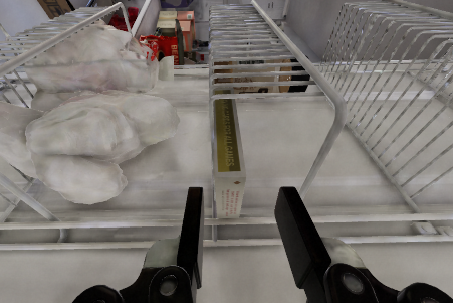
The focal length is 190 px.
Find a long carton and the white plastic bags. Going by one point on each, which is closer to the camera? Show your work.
Long carton: at (228, 183), depth: about 10.9 cm
White plastic bags: at (83, 147), depth: about 16.3 cm
Comparison: 10.9 < 16.3
Closer: long carton
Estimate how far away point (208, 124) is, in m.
0.280
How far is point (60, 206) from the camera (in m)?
0.199
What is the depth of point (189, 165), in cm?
22.6
